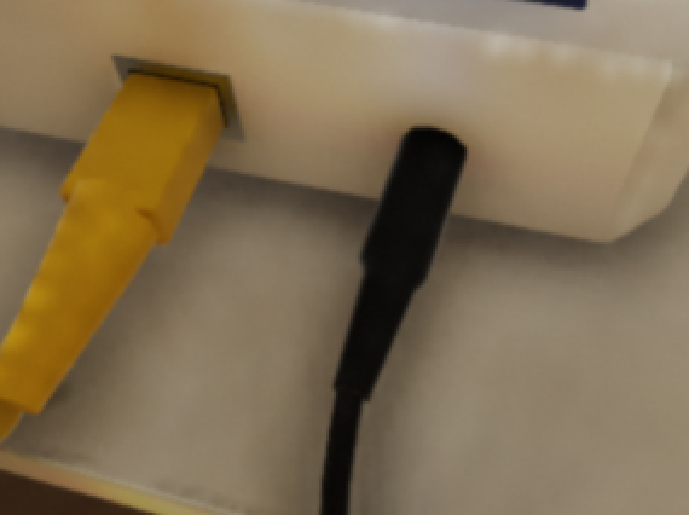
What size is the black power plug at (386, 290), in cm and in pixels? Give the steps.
Physical size ≈ 3.3 cm
Edges: (355, 391), (437, 128)
Size in pixels = √((437 - 355)² + (391 - 128)²) = 275 px
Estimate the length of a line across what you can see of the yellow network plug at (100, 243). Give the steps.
Physical size ≈ 4.2 cm
Edges: (18, 408), (181, 82)
Size in pixels = √((181 - 18)² + (408 - 82)²) = 364 px
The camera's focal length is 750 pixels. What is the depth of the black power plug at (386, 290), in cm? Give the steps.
Depth = focal length × physical size / size in pixels = 750 × 3.3 / 275 = 9.0 cm
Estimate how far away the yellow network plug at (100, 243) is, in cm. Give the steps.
Depth = focal length × physical size / size in pixels = 750 × 4.2 / 364 = 8.7 cm
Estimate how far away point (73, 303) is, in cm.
7.9
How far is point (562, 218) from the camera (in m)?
0.10
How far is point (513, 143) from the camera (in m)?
0.09
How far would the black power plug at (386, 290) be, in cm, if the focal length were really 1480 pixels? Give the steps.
Depth = focal length × physical size / size in pixels = 1480 × 3.3 / 275 = 17.8 cm
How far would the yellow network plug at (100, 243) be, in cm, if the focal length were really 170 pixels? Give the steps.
Depth = focal length × physical size / size in pixels = 170 × 4.2 / 364 = 2.0 cm
